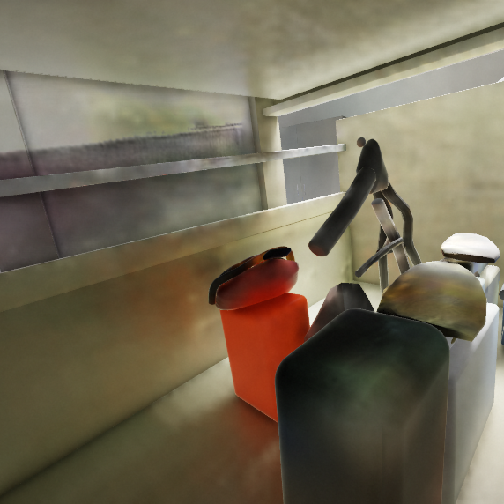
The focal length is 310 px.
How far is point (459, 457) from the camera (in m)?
0.20
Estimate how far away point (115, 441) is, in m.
0.29
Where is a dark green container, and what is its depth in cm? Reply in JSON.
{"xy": [352, 441], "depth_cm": 12.0}
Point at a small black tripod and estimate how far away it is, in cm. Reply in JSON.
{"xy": [368, 178], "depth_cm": 26.1}
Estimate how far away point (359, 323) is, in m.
0.17
